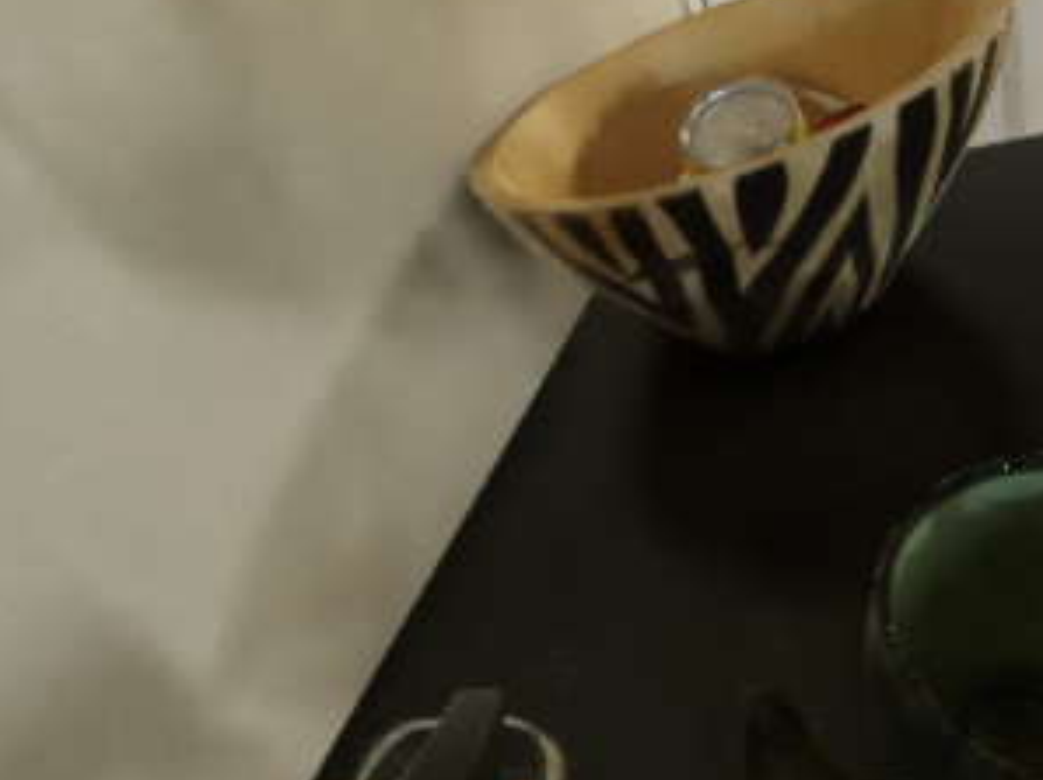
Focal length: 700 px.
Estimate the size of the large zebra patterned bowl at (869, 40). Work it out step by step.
Physical size ≈ 22.7 cm
Opposite edges: (562, 272), (1003, 51)
Size in pixels = √((1003 − 562)² + (272 − 51)²) = 493 px
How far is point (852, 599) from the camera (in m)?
0.288
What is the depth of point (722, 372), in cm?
43.2
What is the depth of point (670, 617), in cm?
31.2
